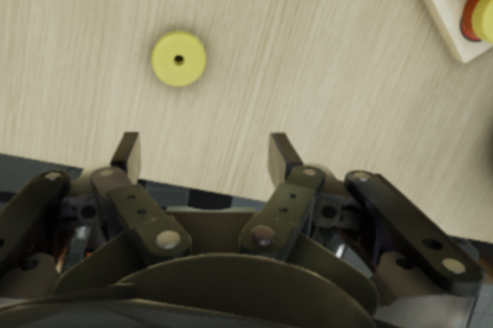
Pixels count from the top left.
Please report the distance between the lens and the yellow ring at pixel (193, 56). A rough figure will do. 28 cm.
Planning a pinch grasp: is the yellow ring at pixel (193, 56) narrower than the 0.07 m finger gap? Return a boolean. True
